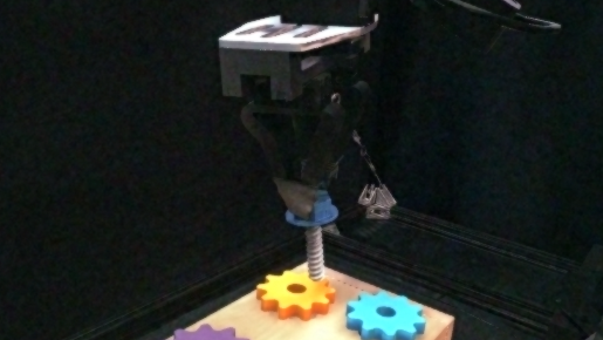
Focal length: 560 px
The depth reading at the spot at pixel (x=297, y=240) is 75 centimetres.
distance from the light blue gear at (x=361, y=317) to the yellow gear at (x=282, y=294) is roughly 6 centimetres
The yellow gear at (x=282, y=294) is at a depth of 38 centimetres.
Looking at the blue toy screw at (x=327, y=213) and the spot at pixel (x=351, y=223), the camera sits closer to the blue toy screw at (x=327, y=213).
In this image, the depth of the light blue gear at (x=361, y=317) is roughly 36 centimetres.
